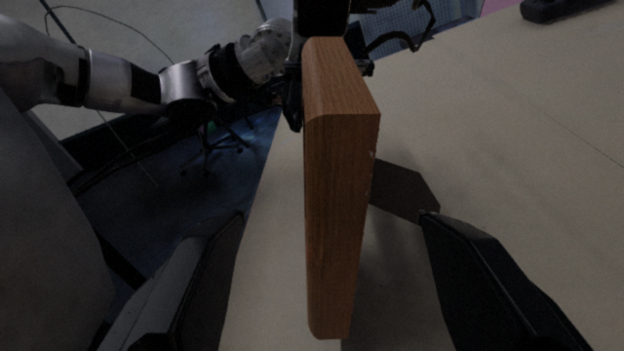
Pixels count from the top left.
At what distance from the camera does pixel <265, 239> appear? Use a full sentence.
The camera is separated from pixel <265, 239> by 15 inches.
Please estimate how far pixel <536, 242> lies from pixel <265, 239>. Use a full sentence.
A string stretched from pixel <536, 242> to pixel <265, 239> would measure 11 inches.
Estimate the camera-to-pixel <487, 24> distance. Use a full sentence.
The distance from the camera to pixel <487, 24> is 28 inches.
